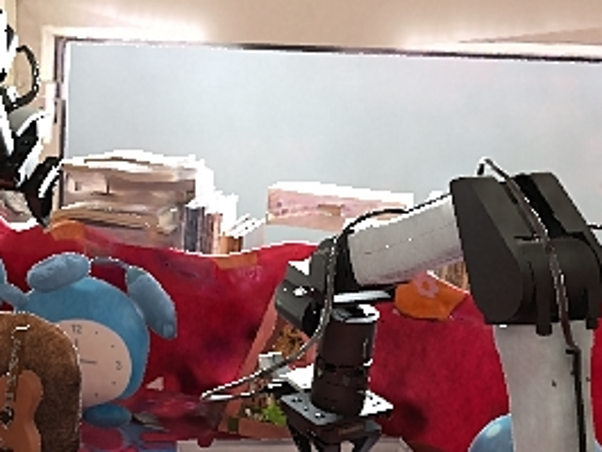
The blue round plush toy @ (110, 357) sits 1.53 meters from the camera.
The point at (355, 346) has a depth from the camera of 1.23 meters.
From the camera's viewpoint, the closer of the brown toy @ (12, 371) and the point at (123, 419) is the brown toy @ (12, 371).
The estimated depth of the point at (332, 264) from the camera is 1.19 meters.
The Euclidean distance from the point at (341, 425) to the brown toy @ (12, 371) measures 0.37 meters.
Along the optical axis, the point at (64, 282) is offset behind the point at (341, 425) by 0.29 meters.
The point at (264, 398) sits 1.58 meters from the camera.
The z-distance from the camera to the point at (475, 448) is 1.31 meters.
